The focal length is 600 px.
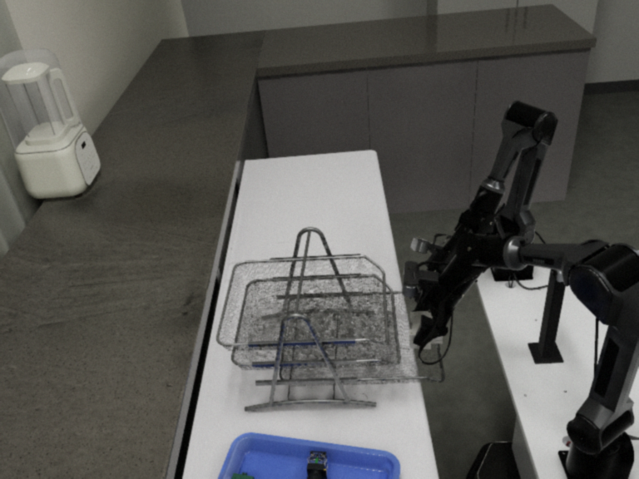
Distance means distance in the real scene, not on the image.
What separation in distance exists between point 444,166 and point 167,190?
1.62 metres

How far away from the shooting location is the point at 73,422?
113.8 cm

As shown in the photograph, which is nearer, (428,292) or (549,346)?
(428,292)

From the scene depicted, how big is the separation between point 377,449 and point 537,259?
0.47 meters

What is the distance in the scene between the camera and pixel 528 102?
2837 millimetres

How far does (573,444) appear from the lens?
1.02 meters

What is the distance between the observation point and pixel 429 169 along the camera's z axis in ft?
9.95

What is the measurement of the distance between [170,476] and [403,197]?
227.4cm

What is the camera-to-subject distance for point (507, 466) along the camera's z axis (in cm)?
177.2

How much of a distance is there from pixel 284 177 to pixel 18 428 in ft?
3.80

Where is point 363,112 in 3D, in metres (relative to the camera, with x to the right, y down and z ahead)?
(0.206, -0.599, 2.857)

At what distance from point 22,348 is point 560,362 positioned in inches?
45.51

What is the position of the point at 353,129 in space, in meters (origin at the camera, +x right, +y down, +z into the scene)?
(0.162, -0.529, 2.905)

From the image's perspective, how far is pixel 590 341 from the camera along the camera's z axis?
1319mm

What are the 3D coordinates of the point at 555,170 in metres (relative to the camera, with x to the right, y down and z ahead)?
(1.186, -0.349, 3.043)

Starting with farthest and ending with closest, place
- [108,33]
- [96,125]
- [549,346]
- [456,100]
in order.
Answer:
[456,100], [108,33], [96,125], [549,346]

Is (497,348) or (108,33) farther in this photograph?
(108,33)

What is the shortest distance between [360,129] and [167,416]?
2030 millimetres

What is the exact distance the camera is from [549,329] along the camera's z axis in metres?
1.24

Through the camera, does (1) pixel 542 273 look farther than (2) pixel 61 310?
Yes

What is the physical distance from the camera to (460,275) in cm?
109.1

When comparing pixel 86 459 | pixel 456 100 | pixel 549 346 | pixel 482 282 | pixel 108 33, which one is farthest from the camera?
pixel 456 100

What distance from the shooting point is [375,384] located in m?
1.27
